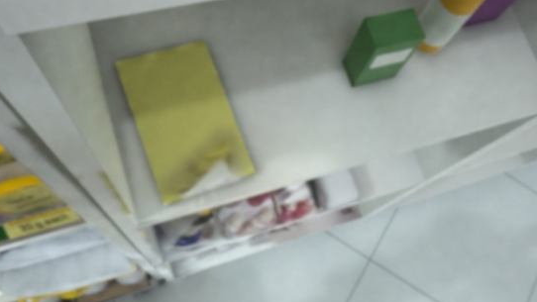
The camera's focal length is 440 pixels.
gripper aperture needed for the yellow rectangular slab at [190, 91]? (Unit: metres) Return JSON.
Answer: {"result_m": 0.108}
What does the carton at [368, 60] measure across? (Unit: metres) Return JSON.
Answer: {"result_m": 0.105}
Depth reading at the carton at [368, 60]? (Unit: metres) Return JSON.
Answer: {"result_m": 0.509}
